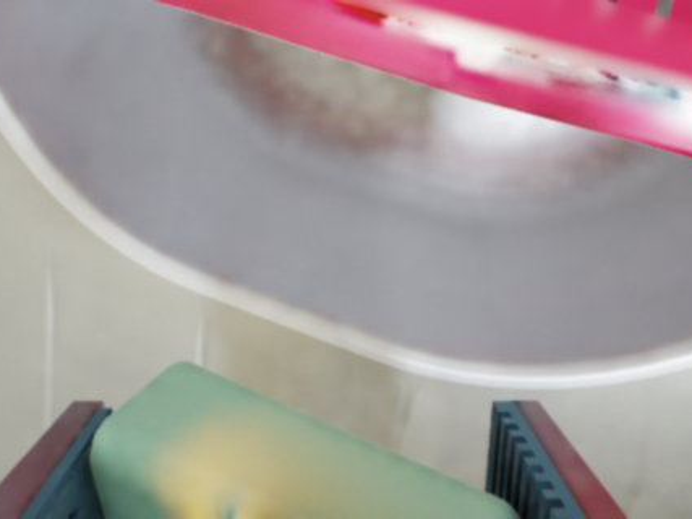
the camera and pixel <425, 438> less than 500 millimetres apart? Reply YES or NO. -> YES
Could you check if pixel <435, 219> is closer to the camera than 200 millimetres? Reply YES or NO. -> NO
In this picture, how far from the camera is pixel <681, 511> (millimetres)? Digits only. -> 199
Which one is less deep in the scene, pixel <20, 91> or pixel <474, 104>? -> pixel <20, 91>
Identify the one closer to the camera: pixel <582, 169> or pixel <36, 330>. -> pixel <36, 330>
